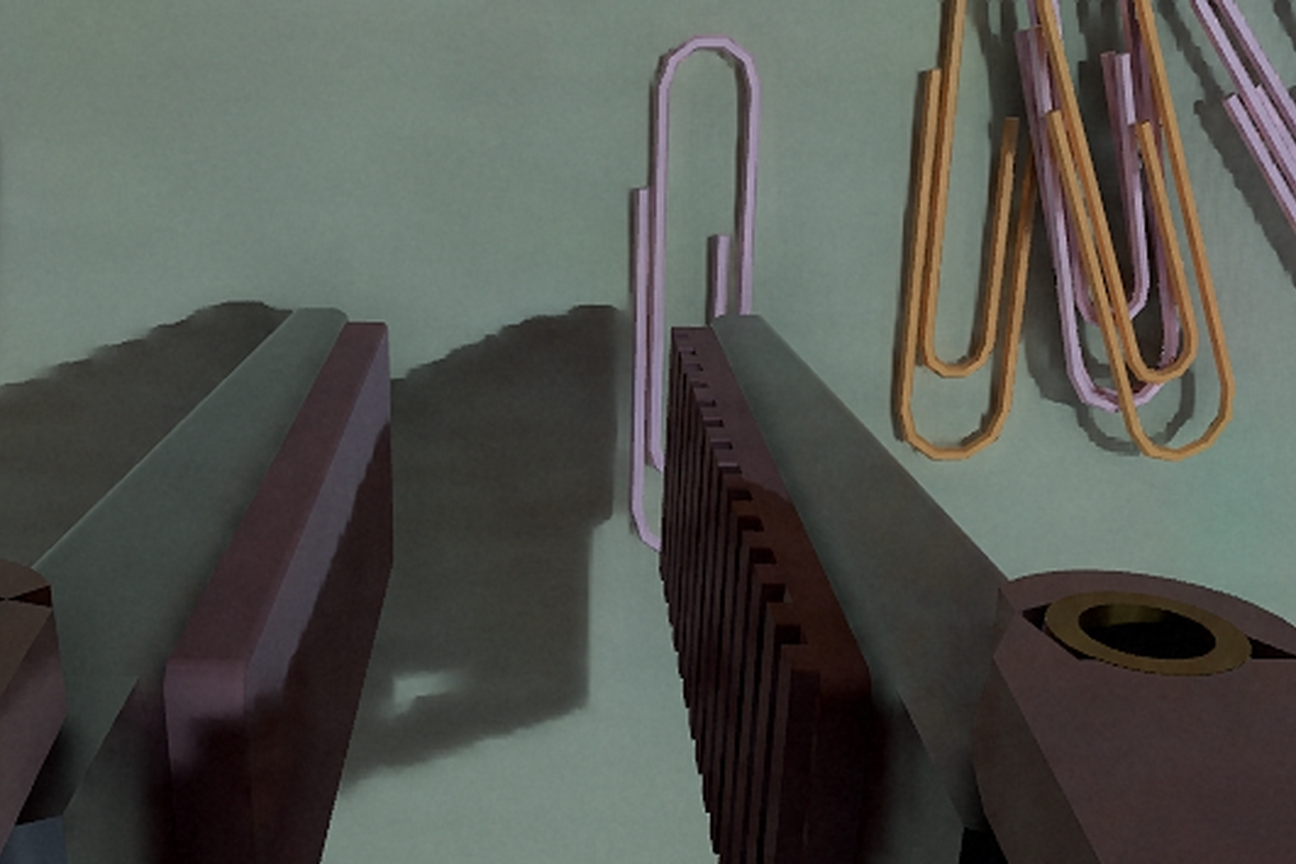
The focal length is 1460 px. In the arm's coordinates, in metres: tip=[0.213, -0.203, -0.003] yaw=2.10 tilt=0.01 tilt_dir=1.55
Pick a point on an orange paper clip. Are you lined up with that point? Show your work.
Orange paper clip: pixel (1148, 20)
Spot straight below the gripper: (528, 363)
Gap right in the image ≈ 0.049 m
Gap up in the image ≈ 0.030 m
Image right, in the arm's axes = (cos(yaw), sin(yaw)) = (cos(2.10), sin(2.10)) = (-0.505, 0.863)
Image up, in the arm's axes = (-sin(yaw), cos(yaw)) = (-0.863, -0.505)
Move = gap right · image right + gap up · image up = 0.049 · (-0.505, 0.863) + 0.030 · (-0.863, -0.505) = (-0.051, 0.027) m
New position = tip + move = (0.213, -0.203) + (-0.051, 0.027) = (0.162, -0.176) m
Length of the move = √((-0.051)² + 0.027²) = 0.058 m
Lined up (within 0.02 m)? 0.058 ≥ 0.02, so no
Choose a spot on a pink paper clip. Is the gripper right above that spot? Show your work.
Pink paper clip: pixel (748, 240)
Spot straight below the gripper: (528, 363)
Gap right in the image ≈ 0.019 m
Gap up in the image ≈ 0.012 m
Image right, in the arm's axes = (cos(yaw), sin(yaw)) = (cos(2.10), sin(2.10)) = (-0.505, 0.863)
Image up, in the arm's axes = (-sin(yaw), cos(yaw)) = (-0.863, -0.505)
Move = gap right · image right + gap up · image up = 0.019 · (-0.505, 0.863) + 0.012 · (-0.863, -0.505) = (-0.020, 0.010) m
New position = tip + move = (0.213, -0.203) + (-0.020, 0.010) = (0.193, -0.193) m
Length of the move = √((-0.020)² + 0.010²) = 0.022 m
Lined up (within 0.02 m)? 0.022 ≥ 0.02, so no
